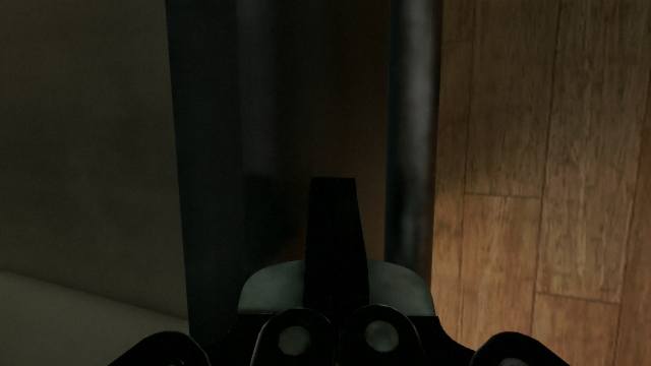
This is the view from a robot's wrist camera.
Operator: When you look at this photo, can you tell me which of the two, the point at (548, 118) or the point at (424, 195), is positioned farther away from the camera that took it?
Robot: the point at (548, 118)
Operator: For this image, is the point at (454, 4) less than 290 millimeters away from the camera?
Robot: no
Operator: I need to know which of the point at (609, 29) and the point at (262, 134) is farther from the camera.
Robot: The point at (609, 29) is the more distant one.
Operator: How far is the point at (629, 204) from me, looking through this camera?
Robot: 638 millimeters.
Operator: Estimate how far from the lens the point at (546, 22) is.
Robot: It's about 646 millimeters away.
